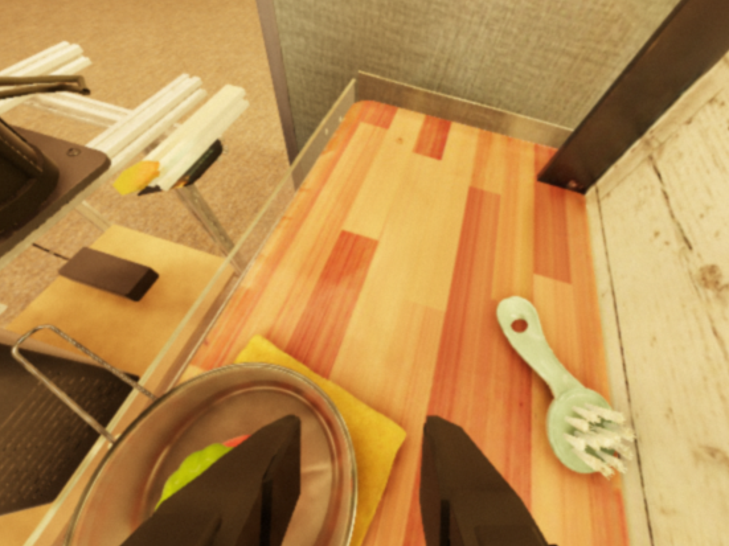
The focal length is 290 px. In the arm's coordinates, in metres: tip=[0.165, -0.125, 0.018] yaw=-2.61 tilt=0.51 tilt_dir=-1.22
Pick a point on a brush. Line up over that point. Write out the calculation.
Brush: at (580, 447)
Going straight down, the gripper lands at: (354, 440)
Offset right in the picture ~ 0.107 m
Offset up in the picture ~ -0.002 m
Picture right, in the arm's axes = (cos(yaw), sin(yaw)) = (cos(-2.61), sin(-2.61)) = (-0.862, -0.507)
Picture up, in the arm's axes = (-sin(yaw), cos(yaw)) = (0.507, -0.862)
Move = offset right * picture right + offset up * picture up = 0.107 * (-0.862, -0.507) + (-0.002) * (0.507, -0.862) = (-0.093, -0.053) m
Target = tip + move = (0.165, -0.125) + (-0.093, -0.053) = (0.072, -0.178) m
Length of the move = sqrt((-0.093)**2 + (-0.053)**2) = 0.107 m
Lined up to begin with (within 0.02 m)? 0.107 >= 0.02, so no
